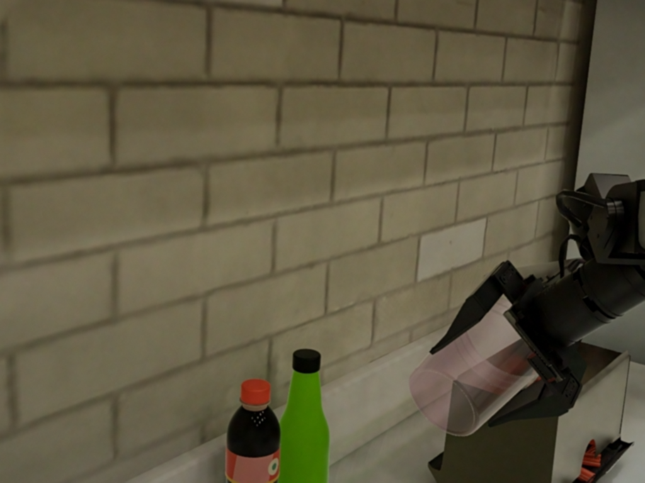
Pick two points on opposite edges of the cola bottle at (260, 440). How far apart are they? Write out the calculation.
Actual size ≈ 5.4 cm
Edge pixels: (226, 439), (280, 441)
Size in pixels = √((280 − 226)² + (441 − 439)²) = 54 px
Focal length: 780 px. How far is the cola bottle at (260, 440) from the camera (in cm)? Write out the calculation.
Distance from the camera = focal length × actual size / size in pixels = 780 × 5.4 / 54 = 78.0 cm
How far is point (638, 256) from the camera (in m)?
0.67
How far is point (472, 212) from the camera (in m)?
1.23
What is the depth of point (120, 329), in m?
0.71
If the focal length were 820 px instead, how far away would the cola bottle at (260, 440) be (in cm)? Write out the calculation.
Distance from the camera = focal length × actual size / size in pixels = 820 × 5.4 / 54 = 82.0 cm
